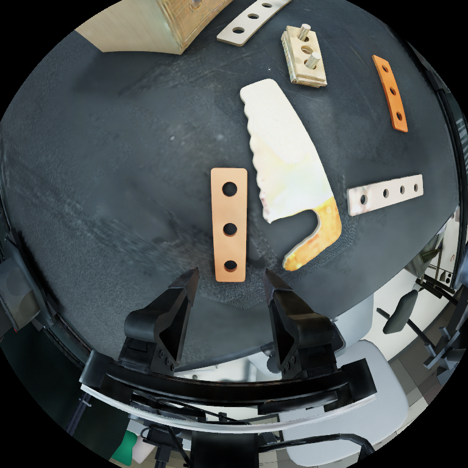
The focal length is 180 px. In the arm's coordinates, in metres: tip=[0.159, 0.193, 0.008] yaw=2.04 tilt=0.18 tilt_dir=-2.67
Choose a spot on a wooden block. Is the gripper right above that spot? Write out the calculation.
Wooden block: pixel (295, 42)
Spot straight below the gripper: (231, 261)
Gap right in the image ≈ 0.061 m
Gap up in the image ≈ 0.220 m
Image right, in the arm's axes = (cos(yaw), sin(yaw)) = (cos(2.04), sin(2.04)) = (-0.452, 0.892)
Image up, in the arm's axes = (-sin(yaw), cos(yaw)) = (-0.892, -0.452)
Move = gap right · image right + gap up · image up = 0.061 · (-0.452, 0.892) + 0.220 · (-0.892, -0.452) = (-0.224, -0.045) m
Goal = tip + move = (0.159, 0.193) + (-0.224, -0.045) = (-0.065, 0.148) m
Length of the move = √((-0.224)² + (-0.045)²) = 0.228 m
Lined up (within 0.02 m)? 0.228 ≥ 0.02, so no
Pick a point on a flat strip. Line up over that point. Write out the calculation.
Flat strip: pixel (224, 214)
Spot straight below the gripper: (231, 261)
Gap right in the image ≈ -0.005 m
Gap up in the image ≈ 0.047 m
Image right, in the arm's axes = (cos(yaw), sin(yaw)) = (cos(2.04), sin(2.04)) = (-0.452, 0.892)
Image up, in the arm's axes = (-sin(yaw), cos(yaw)) = (-0.892, -0.452)
Move = gap right · image right + gap up · image up = -0.005 · (-0.452, 0.892) + 0.047 · (-0.892, -0.452) = (-0.040, -0.026) m
Goal = tip + move = (0.159, 0.193) + (-0.040, -0.026) = (0.119, 0.167) m
Length of the move = √((-0.040)² + (-0.026)²) = 0.048 m
Lined up before moving (within 0.02 m)? 0.048 ≥ 0.02, so no
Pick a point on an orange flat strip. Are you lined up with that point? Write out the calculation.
Orange flat strip: pixel (402, 124)
Spot straight below the gripper: (231, 261)
Gap right in the image ≈ 0.211 m
Gap up in the image ≈ 0.171 m
Image right, in the arm's axes = (cos(yaw), sin(yaw)) = (cos(2.04), sin(2.04)) = (-0.452, 0.892)
Image up, in the arm's axes = (-sin(yaw), cos(yaw)) = (-0.892, -0.452)
Move = gap right · image right + gap up · image up = 0.211 · (-0.452, 0.892) + 0.171 · (-0.892, -0.452) = (-0.248, 0.111) m
Goal = tip + move = (0.159, 0.193) + (-0.248, 0.111) = (-0.089, 0.304) m
Length of the move = √((-0.248)² + 0.111²) = 0.272 m
Lined up (within 0.02 m)? 0.272 ≥ 0.02, so no
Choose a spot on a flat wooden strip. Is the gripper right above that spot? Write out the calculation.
Flat wooden strip: pixel (228, 38)
Spot straight below the gripper: (231, 261)
Gap right in the image ≈ -0.002 m
Gap up in the image ≈ 0.233 m
Image right, in the arm's axes = (cos(yaw), sin(yaw)) = (cos(2.04), sin(2.04)) = (-0.452, 0.892)
Image up, in the arm's axes = (-sin(yaw), cos(yaw)) = (-0.892, -0.452)
Move = gap right · image right + gap up · image up = -0.002 · (-0.452, 0.892) + 0.233 · (-0.892, -0.452) = (-0.207, -0.107) m
Goal = tip + move = (0.159, 0.193) + (-0.207, -0.107) = (-0.048, 0.086) m
Length of the move = √((-0.207)² + (-0.107)²) = 0.233 m
Lined up (within 0.02 m)? 0.233 ≥ 0.02, so no
